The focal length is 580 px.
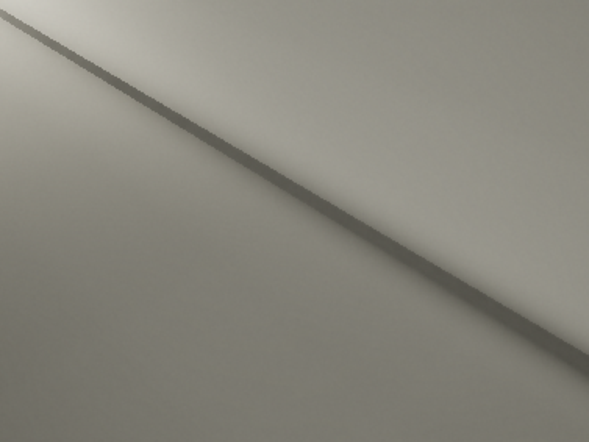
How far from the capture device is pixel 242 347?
93 millimetres

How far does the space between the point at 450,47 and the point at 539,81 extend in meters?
0.014

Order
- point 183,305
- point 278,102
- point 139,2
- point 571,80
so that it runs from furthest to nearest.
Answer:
1. point 139,2
2. point 278,102
3. point 183,305
4. point 571,80

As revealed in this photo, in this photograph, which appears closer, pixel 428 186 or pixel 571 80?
pixel 571 80

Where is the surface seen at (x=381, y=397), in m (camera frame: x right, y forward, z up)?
(0.013, 0.088, -0.026)

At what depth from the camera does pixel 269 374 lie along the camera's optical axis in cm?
9.0

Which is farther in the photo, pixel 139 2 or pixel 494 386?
pixel 139 2

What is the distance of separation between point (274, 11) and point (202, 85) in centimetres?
3.3

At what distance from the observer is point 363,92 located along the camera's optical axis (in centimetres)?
10.4

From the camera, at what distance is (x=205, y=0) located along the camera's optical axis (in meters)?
0.124

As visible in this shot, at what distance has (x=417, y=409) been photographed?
0.283ft

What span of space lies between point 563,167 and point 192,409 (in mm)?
63

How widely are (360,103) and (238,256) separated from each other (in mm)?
36

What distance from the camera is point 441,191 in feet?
0.330

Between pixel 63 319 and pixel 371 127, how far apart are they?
6.3 centimetres

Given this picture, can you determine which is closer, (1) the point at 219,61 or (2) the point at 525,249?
(2) the point at 525,249

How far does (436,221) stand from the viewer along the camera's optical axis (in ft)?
0.342

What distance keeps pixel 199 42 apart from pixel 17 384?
8.3 cm

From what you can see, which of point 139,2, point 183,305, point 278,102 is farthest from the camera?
point 139,2

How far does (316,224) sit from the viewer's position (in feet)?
0.394

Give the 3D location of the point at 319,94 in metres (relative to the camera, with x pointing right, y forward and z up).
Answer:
(0.005, 0.111, 0.024)

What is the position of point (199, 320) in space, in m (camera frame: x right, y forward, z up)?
(-0.016, 0.097, -0.017)

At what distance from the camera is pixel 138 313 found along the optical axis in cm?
9.8
